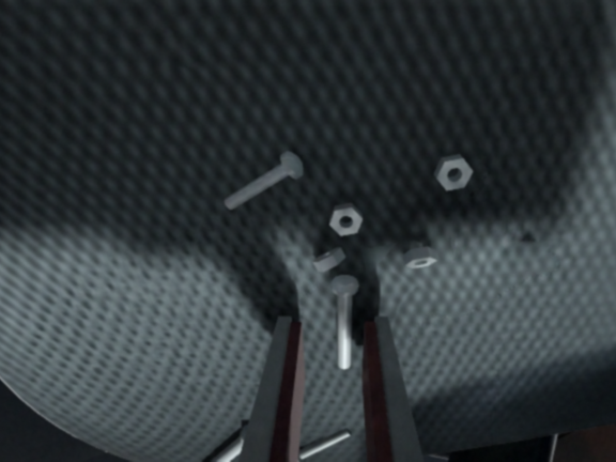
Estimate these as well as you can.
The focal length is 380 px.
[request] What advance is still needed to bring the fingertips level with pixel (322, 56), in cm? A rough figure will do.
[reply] Roughly 1cm.
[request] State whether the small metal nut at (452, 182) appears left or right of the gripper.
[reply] Right, no doubt.
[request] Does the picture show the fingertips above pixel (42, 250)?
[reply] No.
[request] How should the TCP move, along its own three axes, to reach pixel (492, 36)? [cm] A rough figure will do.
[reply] It's 3cm right, 8cm up and 1cm forward.
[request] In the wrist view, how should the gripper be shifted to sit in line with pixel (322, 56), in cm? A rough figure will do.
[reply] The offset is 0cm left and 8cm up.
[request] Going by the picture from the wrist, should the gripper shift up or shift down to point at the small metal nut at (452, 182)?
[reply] Looks like up.
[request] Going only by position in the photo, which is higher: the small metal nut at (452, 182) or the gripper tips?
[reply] The small metal nut at (452, 182) is higher in the photo.
